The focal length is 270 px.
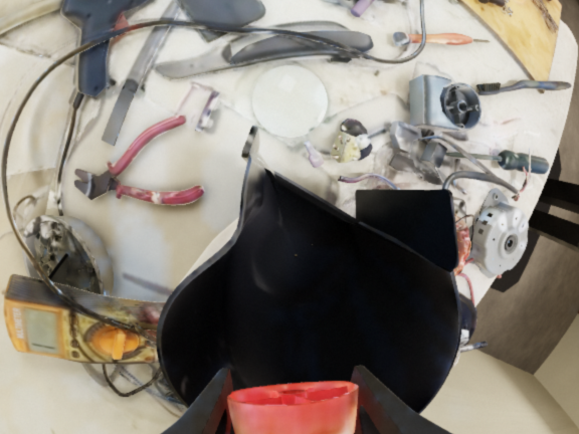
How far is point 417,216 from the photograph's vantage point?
0.125 m

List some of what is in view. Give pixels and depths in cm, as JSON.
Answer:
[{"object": "hot glue gun", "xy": [91, 2], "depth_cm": 11.9}, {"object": "pale yellow electrical component", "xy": [348, 148], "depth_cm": 19.4}, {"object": "red round cap", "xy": [254, 409], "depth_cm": 6.4}]

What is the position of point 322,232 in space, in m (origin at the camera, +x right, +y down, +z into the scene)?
(0.028, 0.013, 0.228)

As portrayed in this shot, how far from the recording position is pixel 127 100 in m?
0.195

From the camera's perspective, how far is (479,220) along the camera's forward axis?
229 mm

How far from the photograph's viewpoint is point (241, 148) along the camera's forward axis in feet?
0.700

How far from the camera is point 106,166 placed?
0.695 feet

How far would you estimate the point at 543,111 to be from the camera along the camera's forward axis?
0.671 feet

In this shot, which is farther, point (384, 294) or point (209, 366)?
point (384, 294)

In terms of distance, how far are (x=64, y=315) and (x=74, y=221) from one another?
103 millimetres

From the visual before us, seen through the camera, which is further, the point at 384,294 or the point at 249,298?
the point at 249,298

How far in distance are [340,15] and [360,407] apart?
0.264 meters

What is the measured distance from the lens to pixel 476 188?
0.226 m

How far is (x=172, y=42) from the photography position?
0.187 meters

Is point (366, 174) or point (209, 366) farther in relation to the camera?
point (366, 174)

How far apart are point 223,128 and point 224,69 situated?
49mm

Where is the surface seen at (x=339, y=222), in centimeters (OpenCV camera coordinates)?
(4.2, 0.5, 22.3)

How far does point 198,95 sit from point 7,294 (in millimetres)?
224
